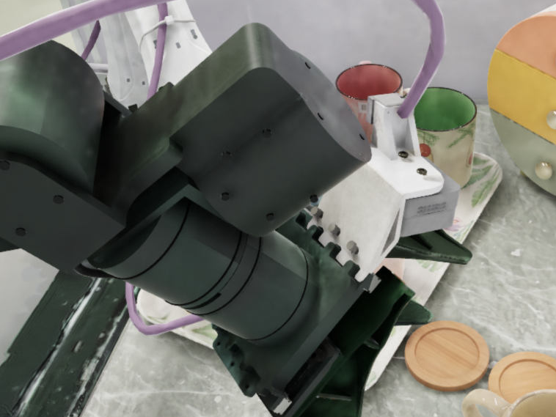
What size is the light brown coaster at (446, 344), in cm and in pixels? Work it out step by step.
True size ≈ 9.0 cm
Opposite edges: (404, 356), (489, 356)
Size in the image = 489 - 404 = 85 px
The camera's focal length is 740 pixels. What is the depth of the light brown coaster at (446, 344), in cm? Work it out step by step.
Depth = focal length · true size / size in the image = 740 · 9.0 / 85 = 78.4 cm
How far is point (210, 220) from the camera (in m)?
0.329
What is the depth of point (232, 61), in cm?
28.7
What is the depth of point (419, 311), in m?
0.657
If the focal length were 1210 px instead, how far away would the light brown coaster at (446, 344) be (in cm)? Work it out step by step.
Depth = focal length · true size / size in the image = 1210 · 9.0 / 85 = 128.1 cm
